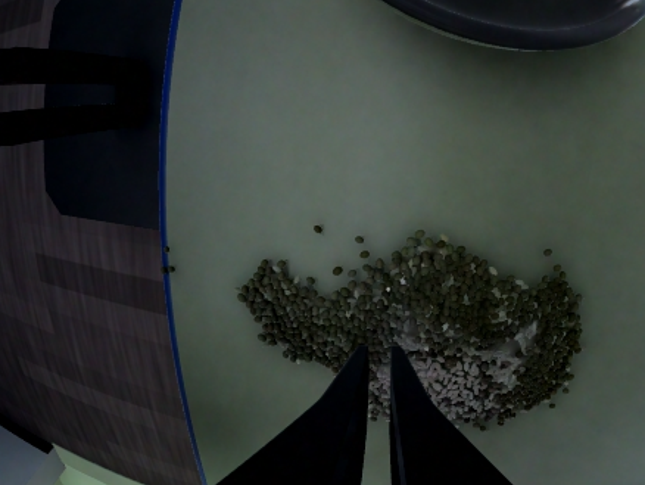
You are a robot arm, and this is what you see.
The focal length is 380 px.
The depth of the spot at column 118, row 326 exceeds that of the spot at column 605, row 444 by 106.4 centimeters.
From the spot at column 118, row 326 to the spot at column 280, row 213 it is 135.7 centimeters.
Measured in 3D, the distance from the spot at column 605, row 444 to the spot at column 326, row 260 is 26.2 centimeters.
Measured point to point, the spot at column 527, row 86 and the spot at column 572, row 459 are 27.1 centimeters apart.
As far as I can tell, the spot at column 326, row 260 is 19.2 centimeters from the camera.
Depth comparison of the spot at column 527, row 86 and the spot at column 385, row 456: the farther is the spot at column 385, row 456.
The camera depth at the spot at column 280, row 213 is 18.8 centimeters.
